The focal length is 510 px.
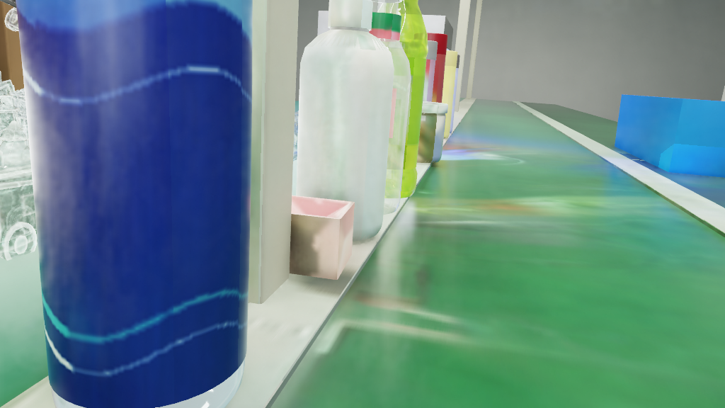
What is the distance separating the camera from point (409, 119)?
0.498m

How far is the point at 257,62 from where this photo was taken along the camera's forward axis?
238 millimetres

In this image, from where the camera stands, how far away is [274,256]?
0.276m

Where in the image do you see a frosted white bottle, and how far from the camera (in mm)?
(334, 67), 339 mm

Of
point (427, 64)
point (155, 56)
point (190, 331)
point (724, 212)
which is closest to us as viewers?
point (155, 56)

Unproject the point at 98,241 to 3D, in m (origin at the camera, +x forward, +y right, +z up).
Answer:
(0.140, -0.073, -0.010)

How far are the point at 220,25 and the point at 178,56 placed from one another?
0.052 feet

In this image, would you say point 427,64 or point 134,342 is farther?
point 427,64

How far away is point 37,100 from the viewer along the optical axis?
0.136 metres

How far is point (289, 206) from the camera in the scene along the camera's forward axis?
0.290 meters

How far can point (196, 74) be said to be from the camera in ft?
0.454

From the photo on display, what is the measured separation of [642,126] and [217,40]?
41.73 inches

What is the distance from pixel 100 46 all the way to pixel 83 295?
0.225 ft

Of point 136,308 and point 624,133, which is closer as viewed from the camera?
point 136,308

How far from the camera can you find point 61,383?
0.511 feet

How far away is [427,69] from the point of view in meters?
0.800

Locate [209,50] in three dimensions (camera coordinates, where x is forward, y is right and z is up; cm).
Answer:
(14.0, -4.2, 4.2)

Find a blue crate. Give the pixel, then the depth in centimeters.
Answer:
(655, 133), 93.0 centimeters
